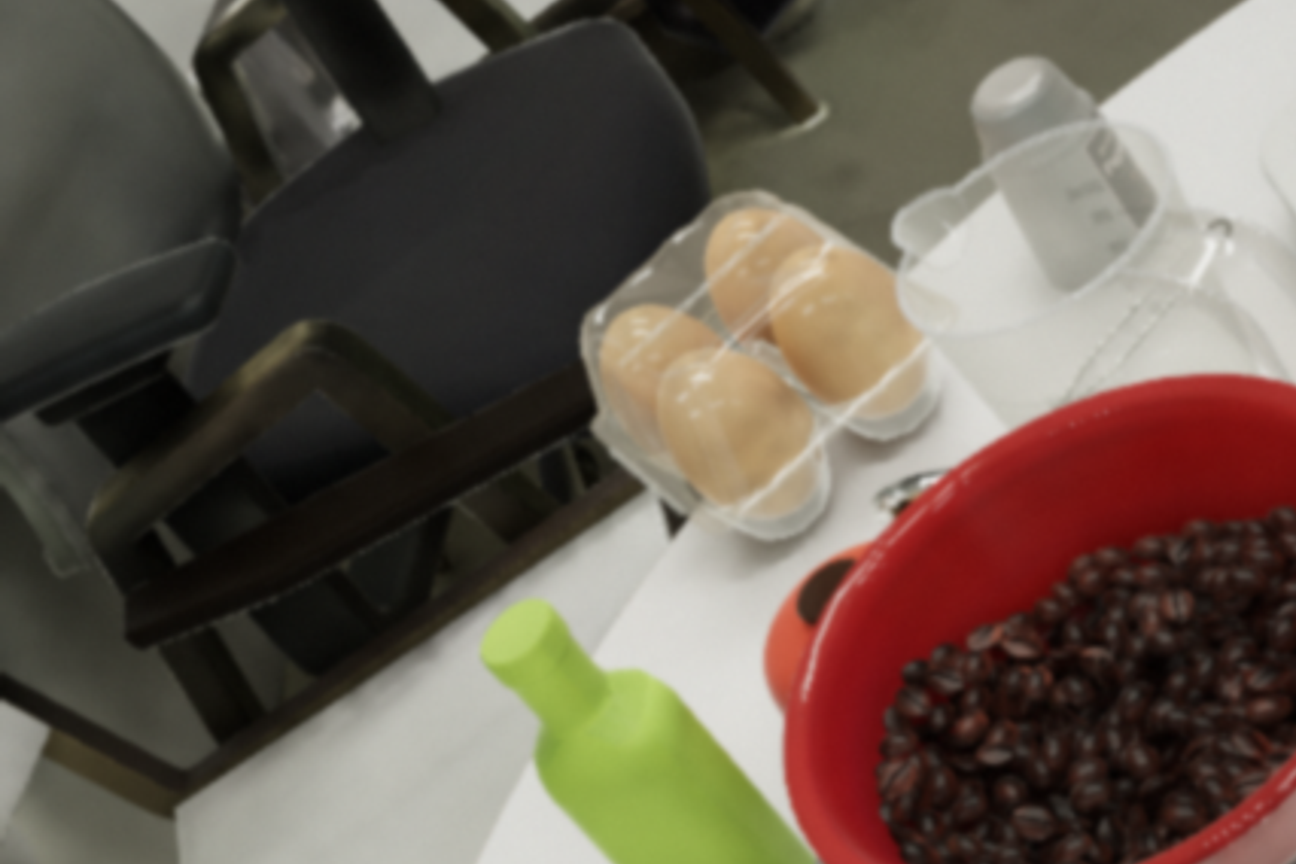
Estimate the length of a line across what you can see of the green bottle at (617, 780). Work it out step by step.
Physical size ≈ 4.1 cm
Opposite edges: (572, 821), (693, 713)
Size in pixels = √((693 − 572)² + (821 − 713)²) = 162 px
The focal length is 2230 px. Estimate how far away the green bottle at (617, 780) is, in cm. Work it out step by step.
Depth = focal length × physical size / size in pixels = 2230 × 4.1 / 162 = 56.4 cm
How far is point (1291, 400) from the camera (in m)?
0.539
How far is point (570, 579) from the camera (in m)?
1.342
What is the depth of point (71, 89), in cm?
170.7
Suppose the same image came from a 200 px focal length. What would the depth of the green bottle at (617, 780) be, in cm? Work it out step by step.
Depth = focal length × physical size / size in pixels = 200 × 4.1 / 162 = 5.1 cm
